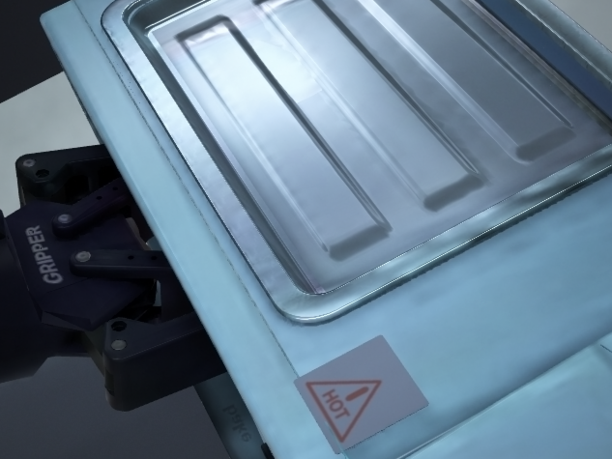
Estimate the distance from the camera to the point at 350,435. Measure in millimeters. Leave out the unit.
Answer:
397
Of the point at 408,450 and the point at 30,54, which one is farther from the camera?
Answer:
point at 30,54
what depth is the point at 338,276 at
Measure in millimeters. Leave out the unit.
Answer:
456
